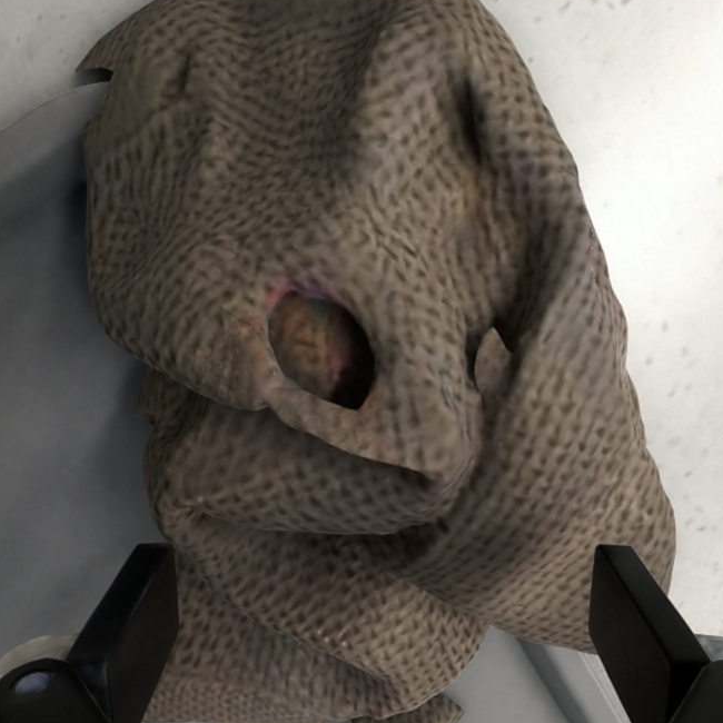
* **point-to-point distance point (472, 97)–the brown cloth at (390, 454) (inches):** 3.2
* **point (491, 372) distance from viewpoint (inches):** 6.2
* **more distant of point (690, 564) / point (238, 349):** point (690, 564)
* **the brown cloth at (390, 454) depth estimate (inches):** 5.8
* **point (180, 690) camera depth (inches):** 8.9
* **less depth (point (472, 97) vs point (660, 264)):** point (472, 97)
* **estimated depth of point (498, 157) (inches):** 6.1
